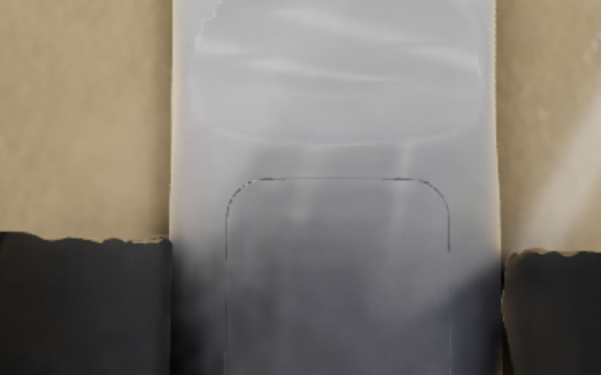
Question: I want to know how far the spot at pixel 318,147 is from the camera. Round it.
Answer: In this image, the depth of the spot at pixel 318,147 is roughly 10 cm.

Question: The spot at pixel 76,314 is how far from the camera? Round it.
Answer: Relative to the camera, the spot at pixel 76,314 sits at a depth of 6 cm.

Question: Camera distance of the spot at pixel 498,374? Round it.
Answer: The spot at pixel 498,374 has a depth from the camera of 10 cm.

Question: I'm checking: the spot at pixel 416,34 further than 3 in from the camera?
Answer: Yes

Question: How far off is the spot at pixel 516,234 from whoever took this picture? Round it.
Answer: The depth of the spot at pixel 516,234 is 12 cm.

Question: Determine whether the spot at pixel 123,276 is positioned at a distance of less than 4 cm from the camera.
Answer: No

